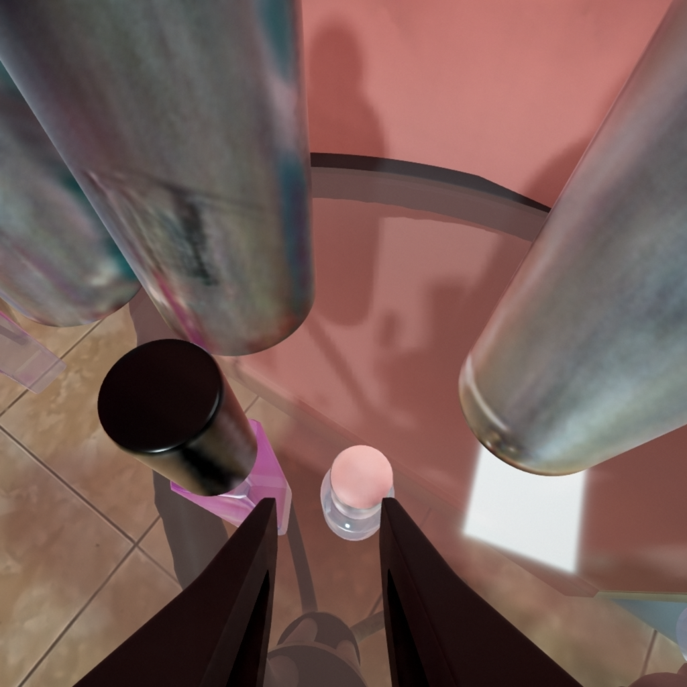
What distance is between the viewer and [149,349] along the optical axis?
67mm

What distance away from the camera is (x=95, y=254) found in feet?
0.599

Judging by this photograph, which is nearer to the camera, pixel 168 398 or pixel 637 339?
pixel 168 398

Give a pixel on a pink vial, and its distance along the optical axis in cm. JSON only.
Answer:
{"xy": [39, 373], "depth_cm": 18.7}

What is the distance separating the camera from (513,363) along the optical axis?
0.138 metres

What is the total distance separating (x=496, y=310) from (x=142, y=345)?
117 mm

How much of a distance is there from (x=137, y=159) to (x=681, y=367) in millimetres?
129

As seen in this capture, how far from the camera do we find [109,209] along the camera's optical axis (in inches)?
5.10

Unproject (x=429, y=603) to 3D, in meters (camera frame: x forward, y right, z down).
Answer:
(0.064, 0.012, 0.037)

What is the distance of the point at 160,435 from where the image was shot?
2.42 inches

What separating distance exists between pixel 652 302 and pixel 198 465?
87 millimetres

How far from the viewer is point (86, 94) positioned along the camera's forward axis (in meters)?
0.095

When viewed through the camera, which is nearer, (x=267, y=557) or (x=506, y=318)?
(x=267, y=557)

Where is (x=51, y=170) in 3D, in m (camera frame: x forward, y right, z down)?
(0.150, -0.096, -0.057)

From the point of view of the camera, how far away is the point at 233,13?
0.296 ft

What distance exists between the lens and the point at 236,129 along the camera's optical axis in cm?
11.0

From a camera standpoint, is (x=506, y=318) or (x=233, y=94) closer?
(x=233, y=94)

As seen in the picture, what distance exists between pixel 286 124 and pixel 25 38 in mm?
57
